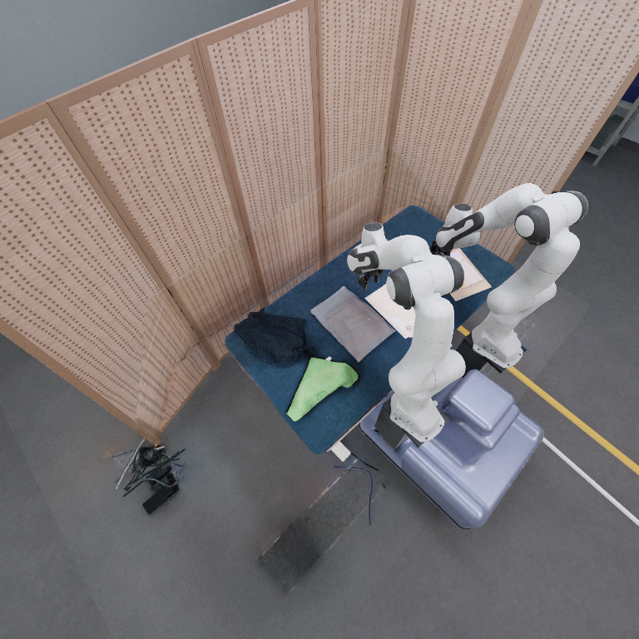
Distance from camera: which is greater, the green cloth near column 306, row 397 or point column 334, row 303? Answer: Point column 334, row 303.
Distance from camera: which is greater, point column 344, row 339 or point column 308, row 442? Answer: Point column 344, row 339.
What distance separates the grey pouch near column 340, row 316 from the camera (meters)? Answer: ~1.67 m.
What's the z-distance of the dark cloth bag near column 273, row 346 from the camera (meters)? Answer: ~1.59 m.
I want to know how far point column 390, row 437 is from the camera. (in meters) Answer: ~1.63 m.
